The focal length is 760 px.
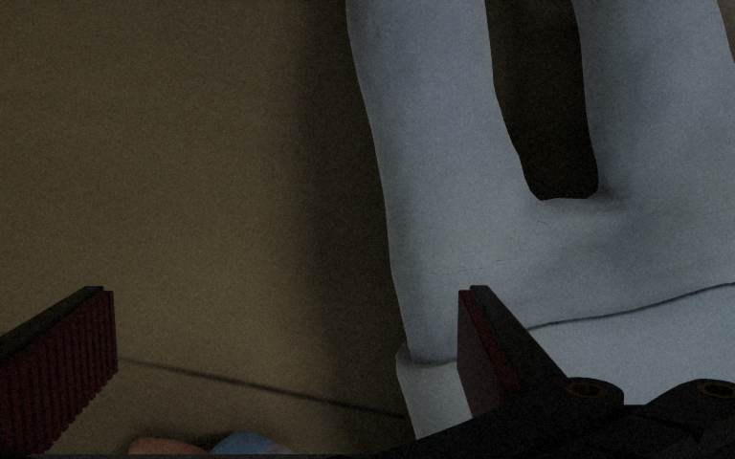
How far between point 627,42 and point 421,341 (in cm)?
13.8

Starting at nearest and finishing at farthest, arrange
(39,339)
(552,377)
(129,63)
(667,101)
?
(552,377) → (39,339) → (667,101) → (129,63)

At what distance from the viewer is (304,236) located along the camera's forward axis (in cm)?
35.7

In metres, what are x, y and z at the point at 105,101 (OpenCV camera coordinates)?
(-0.119, -0.058, 0.347)

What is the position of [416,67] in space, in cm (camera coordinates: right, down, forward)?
(1.8, -6.0, 28.2)

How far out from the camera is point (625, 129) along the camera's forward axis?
286 millimetres

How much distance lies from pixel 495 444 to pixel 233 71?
28.1 centimetres

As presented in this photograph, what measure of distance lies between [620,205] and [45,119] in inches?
9.98

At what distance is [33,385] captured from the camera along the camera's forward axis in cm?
14.4

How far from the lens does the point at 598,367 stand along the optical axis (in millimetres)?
267

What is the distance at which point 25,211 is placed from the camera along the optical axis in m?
0.352

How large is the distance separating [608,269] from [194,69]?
0.200 meters

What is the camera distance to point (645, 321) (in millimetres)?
267

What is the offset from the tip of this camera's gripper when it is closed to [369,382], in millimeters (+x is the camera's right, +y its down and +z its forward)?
(22, 51, 161)

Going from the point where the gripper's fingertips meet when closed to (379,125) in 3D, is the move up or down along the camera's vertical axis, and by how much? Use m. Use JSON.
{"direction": "up", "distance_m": 0.063}

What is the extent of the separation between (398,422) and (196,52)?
0.199m

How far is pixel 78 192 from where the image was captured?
0.352 m

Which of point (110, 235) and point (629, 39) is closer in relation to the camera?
point (629, 39)

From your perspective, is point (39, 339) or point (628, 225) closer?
point (39, 339)

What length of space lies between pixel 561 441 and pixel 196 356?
11.22 inches

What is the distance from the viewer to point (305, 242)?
1.173ft

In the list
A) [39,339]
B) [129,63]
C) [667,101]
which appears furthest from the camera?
[129,63]

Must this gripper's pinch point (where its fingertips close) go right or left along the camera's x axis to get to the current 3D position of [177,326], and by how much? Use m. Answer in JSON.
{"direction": "left", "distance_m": 0.070}

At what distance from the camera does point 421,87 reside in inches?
11.04

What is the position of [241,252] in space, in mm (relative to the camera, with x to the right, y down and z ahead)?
(-59, 11, 357)

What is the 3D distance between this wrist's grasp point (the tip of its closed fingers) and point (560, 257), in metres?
0.116
